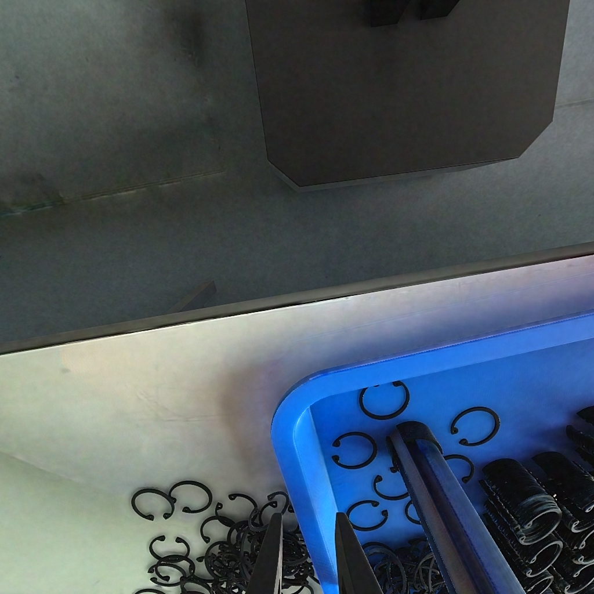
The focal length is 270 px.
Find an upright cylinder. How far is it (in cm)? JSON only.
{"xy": [470, 573], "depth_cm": 12.3}
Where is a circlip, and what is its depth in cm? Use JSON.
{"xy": [164, 495], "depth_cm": 22.2}
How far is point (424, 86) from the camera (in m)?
0.54
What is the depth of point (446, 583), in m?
0.13
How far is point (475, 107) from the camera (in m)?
0.56
